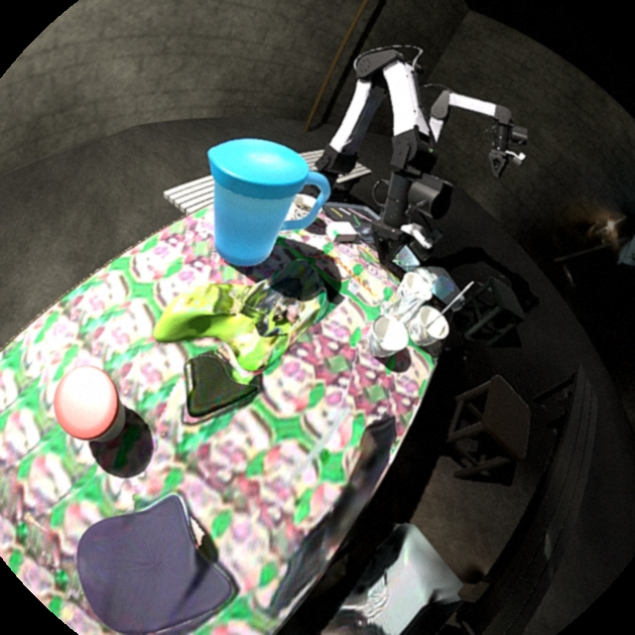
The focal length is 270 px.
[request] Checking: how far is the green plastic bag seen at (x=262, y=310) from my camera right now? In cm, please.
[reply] Its depth is about 43.4 centimetres.
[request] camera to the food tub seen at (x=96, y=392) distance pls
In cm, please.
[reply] Somewhere near 22.2 centimetres.
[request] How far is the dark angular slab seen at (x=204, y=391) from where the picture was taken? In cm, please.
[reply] Estimated at 33.6 centimetres.
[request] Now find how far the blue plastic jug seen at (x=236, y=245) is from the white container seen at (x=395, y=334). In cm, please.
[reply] Close to 31.0 centimetres.
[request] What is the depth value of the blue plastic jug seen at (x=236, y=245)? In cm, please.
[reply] It's roughly 41.8 centimetres from the lens.
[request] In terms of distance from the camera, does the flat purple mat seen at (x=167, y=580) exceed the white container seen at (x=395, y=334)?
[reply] no
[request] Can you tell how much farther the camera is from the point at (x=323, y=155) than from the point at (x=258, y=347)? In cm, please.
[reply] 23.0 centimetres, approximately.
